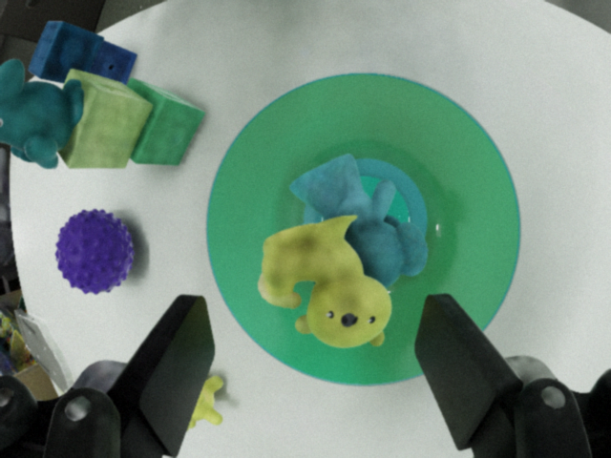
(1) Could you estimate how far the purple ball at (85, 259) is from the camera?
Solution: around 0.185 m
(2) how much behind the teal toy at (38, 118) is the dark blue block at (52, 52)
Solution: around 0.037 m
(3) What depth does the camera see the light green block at (115, 129) at?
Solution: around 0.146 m
(4) dist point (356, 439) to the teal toy at (38, 118)?
Solution: around 0.371 m
(5) What is the distance between the camera and point (156, 140)?
Solution: around 0.181 m
(6) Say which is more distant from the camera: point (356, 439) or the yellow toy at (307, 255).
Solution: point (356, 439)
(7) Point (379, 53) to the purple ball at (85, 259), how far?
Solution: around 0.291 m
